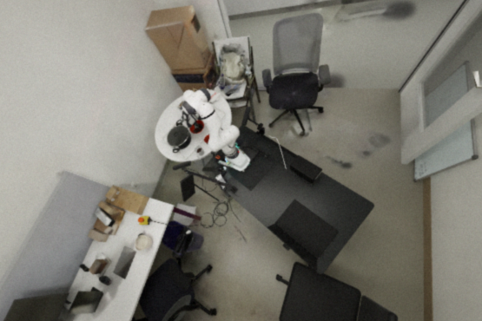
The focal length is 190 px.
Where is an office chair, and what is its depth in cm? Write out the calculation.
Location: (295, 46)
Edge pixels: (288, 17), (303, 135)
Span in pixels = √((303 − 288)² + (135 − 17)²) = 119 px
Actual span ≈ 125.2 cm
Depth = focal length × actual span ÷ span in pixels = 190 × 125.2 ÷ 119 = 199.9 cm
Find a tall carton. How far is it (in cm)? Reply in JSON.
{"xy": [171, 26], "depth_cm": 197.0}
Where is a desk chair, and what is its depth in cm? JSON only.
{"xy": [165, 287], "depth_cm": 177.9}
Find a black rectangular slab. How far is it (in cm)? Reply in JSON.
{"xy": [312, 311], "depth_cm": 139.1}
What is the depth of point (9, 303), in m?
1.383
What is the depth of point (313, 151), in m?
2.298
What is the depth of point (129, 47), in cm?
198.2
